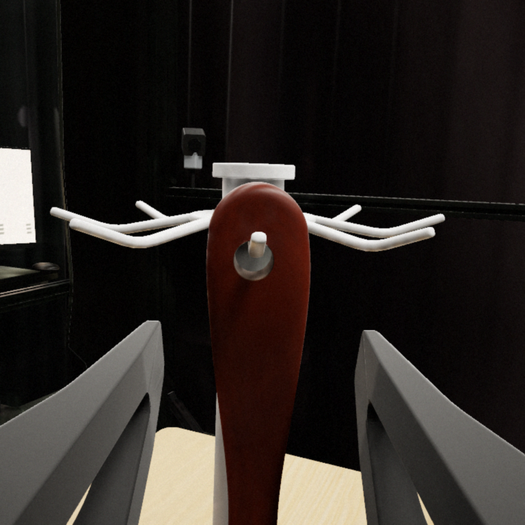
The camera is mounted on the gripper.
The lateral correction needed for the white hook stand located at (192, 225) is to the left.
Projected onto the approach axis, the distance from the fingertips to the spot at (217, 477) comes to 2.4 cm.
Moving straight along its axis, the tool tip reaches the level of the brown wooden spoon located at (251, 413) after 0.7 cm.
